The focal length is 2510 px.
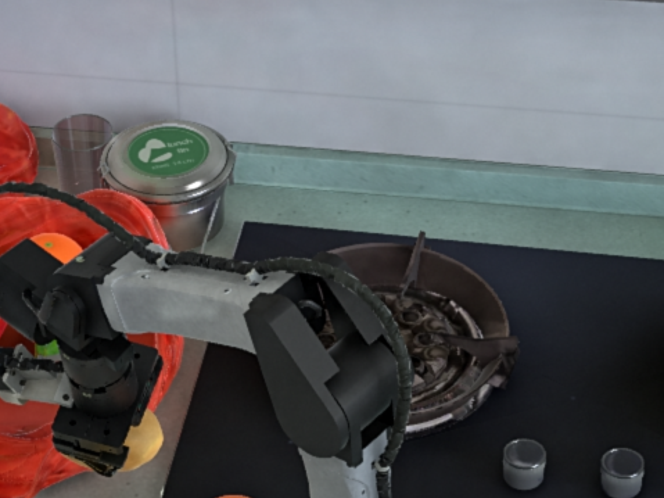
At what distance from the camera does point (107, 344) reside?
79.94 inches

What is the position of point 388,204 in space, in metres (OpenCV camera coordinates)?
(0.060, -0.047, 2.676)

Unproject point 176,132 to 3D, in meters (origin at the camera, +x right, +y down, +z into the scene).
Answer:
(-0.162, -0.122, 2.624)

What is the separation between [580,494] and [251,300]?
1.903 ft

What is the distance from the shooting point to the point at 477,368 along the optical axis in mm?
2430

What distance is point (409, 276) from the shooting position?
2.48 metres

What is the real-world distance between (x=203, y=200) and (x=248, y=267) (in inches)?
28.00

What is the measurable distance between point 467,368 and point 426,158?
0.32m

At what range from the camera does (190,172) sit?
257.0cm

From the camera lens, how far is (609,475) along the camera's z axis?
2.29 m

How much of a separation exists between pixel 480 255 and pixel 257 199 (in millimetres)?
259

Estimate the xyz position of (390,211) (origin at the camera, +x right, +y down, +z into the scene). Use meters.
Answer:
(0.062, -0.040, 2.667)

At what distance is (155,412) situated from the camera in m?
2.42

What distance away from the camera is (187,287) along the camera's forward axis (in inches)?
74.98

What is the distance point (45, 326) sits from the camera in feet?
6.75

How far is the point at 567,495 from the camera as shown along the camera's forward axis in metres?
2.32
